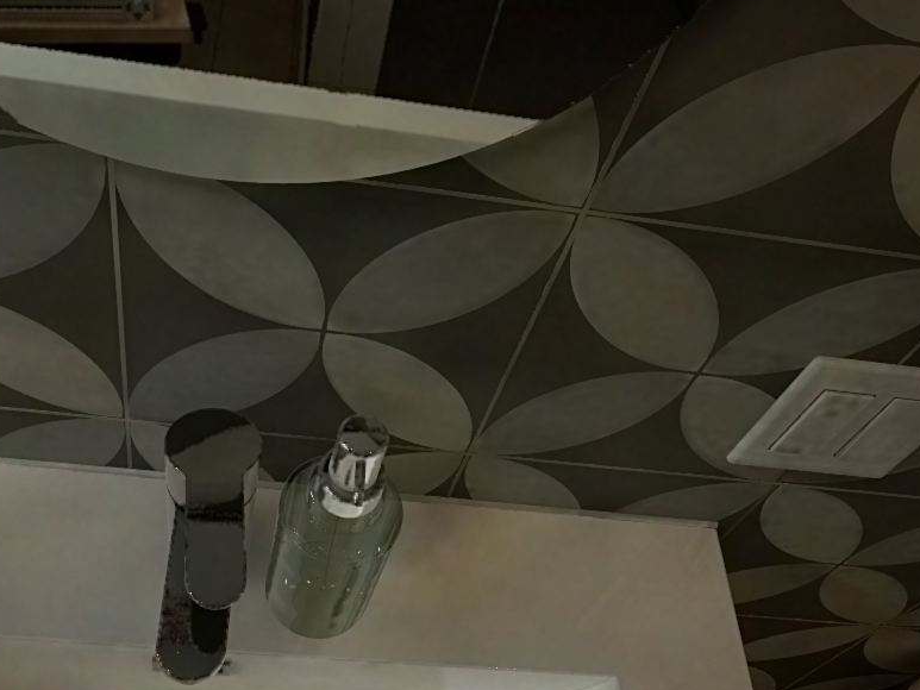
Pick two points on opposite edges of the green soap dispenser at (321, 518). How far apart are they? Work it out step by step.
Actual size ~ 6.8 cm
Opposite edges: (279, 500), (391, 550)
Size in the image = sqrt((391 - 279)**2 + (550 - 500)**2) = 123 px
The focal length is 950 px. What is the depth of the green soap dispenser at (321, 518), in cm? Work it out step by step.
Depth = focal length * actual size / size in the image = 950 * 6.8 / 123 = 52.5 cm
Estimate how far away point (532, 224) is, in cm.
46.3
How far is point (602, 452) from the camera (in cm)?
63.2
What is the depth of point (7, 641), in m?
0.58
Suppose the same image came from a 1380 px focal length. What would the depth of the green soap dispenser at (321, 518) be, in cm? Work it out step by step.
Depth = focal length * actual size / size in the image = 1380 * 6.8 / 123 = 76.3 cm
